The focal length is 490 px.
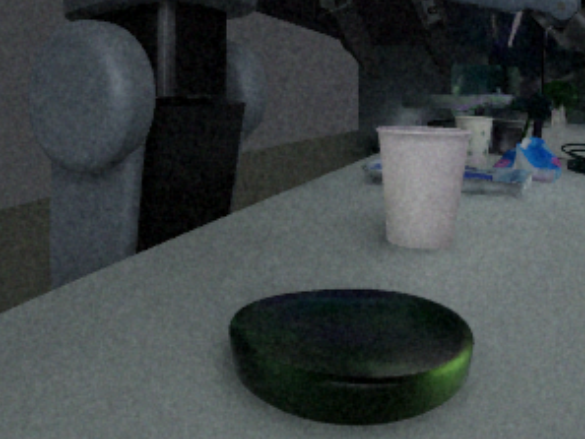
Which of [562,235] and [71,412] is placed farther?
[562,235]

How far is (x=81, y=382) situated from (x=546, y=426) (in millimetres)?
178

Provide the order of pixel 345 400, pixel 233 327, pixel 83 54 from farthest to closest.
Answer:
pixel 83 54 > pixel 233 327 > pixel 345 400

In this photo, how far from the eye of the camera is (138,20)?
16.91 inches

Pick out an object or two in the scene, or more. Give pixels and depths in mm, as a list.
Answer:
- dark shallow round container [402,373]: 161 mm
- plain cup [422,221]: 347 mm
- wet wipes pack [517,186]: 531 mm

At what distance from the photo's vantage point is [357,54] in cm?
37.5

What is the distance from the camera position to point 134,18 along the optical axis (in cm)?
43.0

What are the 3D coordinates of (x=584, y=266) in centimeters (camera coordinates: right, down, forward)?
(20.6, 3.2, 30.3)

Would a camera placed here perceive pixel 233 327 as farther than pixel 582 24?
No

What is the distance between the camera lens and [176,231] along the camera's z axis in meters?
0.495

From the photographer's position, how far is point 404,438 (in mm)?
149

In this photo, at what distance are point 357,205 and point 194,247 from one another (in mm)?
200

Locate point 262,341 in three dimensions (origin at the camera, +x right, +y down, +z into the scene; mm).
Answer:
(-11, 47, 185)

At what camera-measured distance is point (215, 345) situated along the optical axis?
0.215 metres

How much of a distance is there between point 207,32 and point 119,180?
6.91 inches

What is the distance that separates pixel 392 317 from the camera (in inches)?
8.41

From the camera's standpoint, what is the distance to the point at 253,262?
12.96 inches

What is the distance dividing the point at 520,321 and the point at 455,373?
85mm
